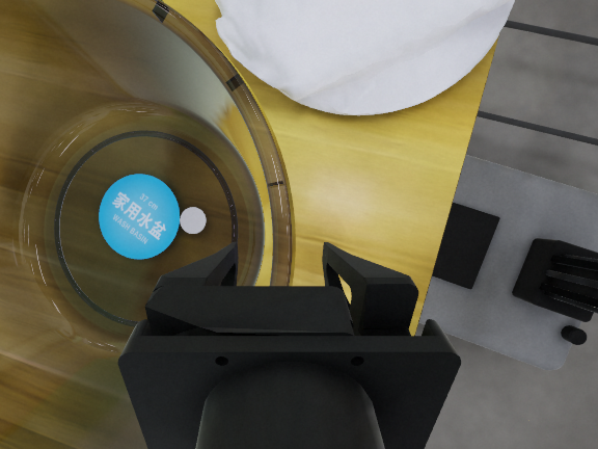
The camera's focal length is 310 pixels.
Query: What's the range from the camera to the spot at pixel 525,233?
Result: 85.3 centimetres
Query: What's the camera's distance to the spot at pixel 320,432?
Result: 7.7 centimetres
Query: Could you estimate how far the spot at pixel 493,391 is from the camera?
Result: 105.3 centimetres
